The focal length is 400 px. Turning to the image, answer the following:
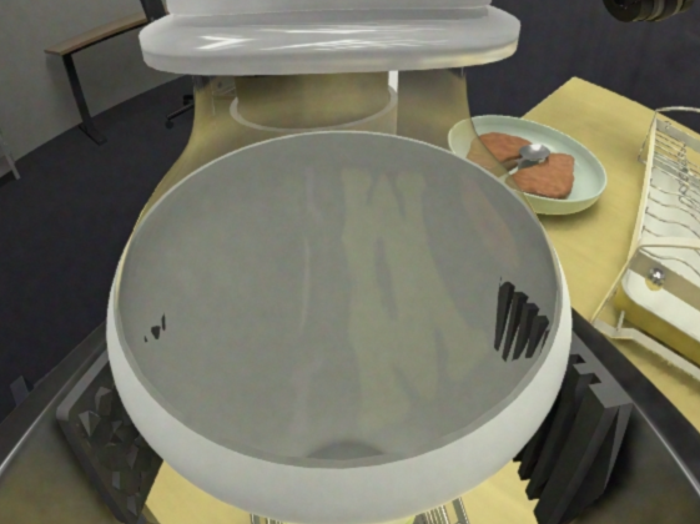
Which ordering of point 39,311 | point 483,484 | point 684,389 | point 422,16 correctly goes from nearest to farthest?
1. point 422,16
2. point 483,484
3. point 684,389
4. point 39,311

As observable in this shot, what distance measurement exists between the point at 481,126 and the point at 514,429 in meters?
0.54

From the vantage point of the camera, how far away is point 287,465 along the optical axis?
0.03 metres

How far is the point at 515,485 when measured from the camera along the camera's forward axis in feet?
0.67

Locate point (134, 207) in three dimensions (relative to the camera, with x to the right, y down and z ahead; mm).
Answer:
(-1030, -266, 1688)

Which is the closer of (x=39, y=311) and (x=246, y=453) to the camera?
(x=246, y=453)

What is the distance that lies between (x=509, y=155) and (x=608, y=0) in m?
0.29

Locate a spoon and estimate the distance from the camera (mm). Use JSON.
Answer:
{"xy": [530, 152], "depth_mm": 458}

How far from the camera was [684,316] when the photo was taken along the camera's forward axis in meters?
0.28

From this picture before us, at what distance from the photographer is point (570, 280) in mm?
327

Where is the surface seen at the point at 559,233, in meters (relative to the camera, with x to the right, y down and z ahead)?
(0.218, -0.031, 0.373)

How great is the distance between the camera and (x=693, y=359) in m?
0.25

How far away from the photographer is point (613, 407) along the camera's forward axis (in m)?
0.03

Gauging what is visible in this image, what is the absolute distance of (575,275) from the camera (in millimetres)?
331

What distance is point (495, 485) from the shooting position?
20.6cm

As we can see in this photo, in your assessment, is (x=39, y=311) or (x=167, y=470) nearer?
(x=167, y=470)

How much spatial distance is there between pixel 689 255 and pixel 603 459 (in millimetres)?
474

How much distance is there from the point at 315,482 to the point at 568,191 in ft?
1.50
